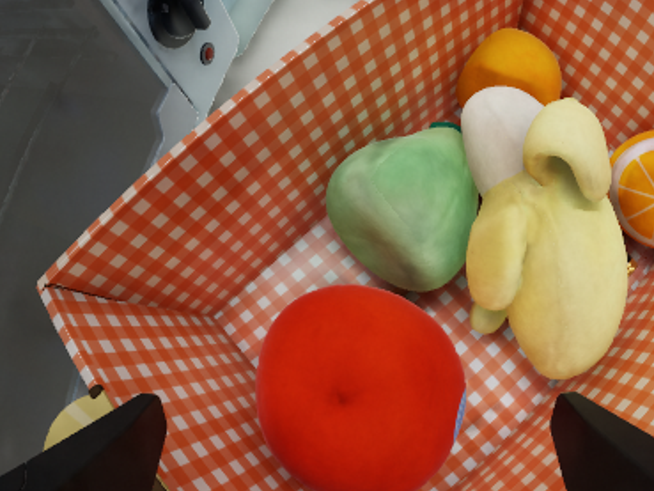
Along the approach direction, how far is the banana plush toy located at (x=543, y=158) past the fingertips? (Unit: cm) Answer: Estimated 7.4 centimetres.
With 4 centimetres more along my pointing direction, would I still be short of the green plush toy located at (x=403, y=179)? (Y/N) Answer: Y.
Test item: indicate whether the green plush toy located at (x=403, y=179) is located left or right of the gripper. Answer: Right for the green plush toy located at (x=403, y=179).
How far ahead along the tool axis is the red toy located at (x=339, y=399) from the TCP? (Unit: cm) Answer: Close to 3.0 centimetres.
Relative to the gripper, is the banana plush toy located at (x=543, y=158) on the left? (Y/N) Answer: N.
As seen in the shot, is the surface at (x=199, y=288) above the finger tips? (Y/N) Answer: Y.
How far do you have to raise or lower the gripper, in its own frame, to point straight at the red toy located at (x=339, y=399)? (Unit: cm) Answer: Move the gripper 1.7 centimetres down.
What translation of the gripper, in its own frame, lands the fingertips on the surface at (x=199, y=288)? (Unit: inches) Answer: Move 2.6 inches left, 0.6 inches down and 3.9 inches forward.
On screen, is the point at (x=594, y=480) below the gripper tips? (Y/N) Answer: Y.
